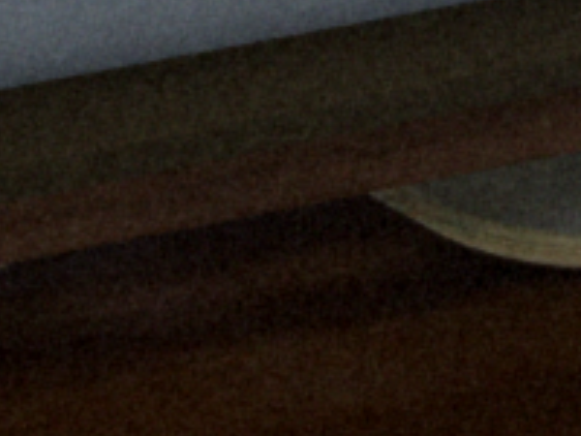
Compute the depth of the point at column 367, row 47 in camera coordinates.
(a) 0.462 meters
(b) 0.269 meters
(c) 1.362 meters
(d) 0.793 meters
a
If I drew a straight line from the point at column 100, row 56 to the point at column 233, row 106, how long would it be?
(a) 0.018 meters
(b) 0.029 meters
b
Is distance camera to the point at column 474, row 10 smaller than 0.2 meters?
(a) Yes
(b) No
b
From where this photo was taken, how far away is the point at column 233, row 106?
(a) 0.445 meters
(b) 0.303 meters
a
